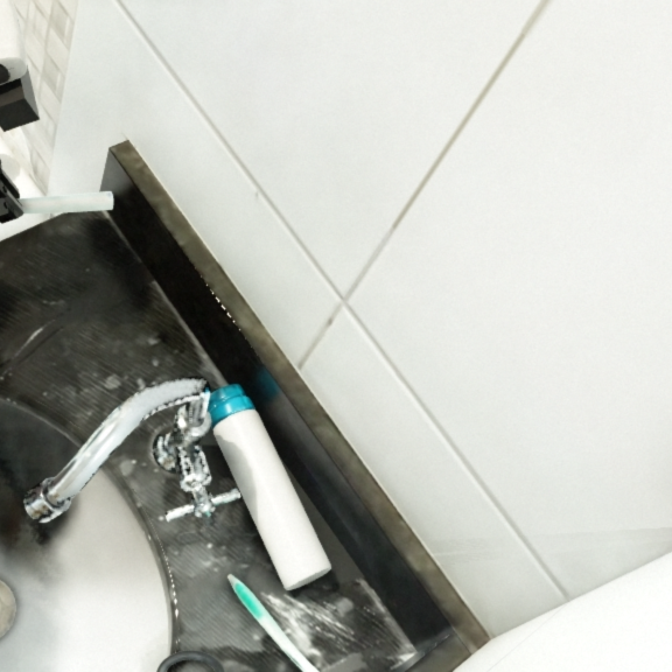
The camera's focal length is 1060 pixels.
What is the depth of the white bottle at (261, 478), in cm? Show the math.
True span ≈ 14.5 cm
Edge pixels: (231, 415), (310, 582)
Span in the image = √((310 - 231)² + (582 - 415)²) = 185 px
Distance = focal length · true span / span in the image = 1060 · 14.5 / 185 = 83.1 cm
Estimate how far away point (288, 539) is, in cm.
82.0
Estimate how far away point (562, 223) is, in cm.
56.0
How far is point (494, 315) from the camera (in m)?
0.634
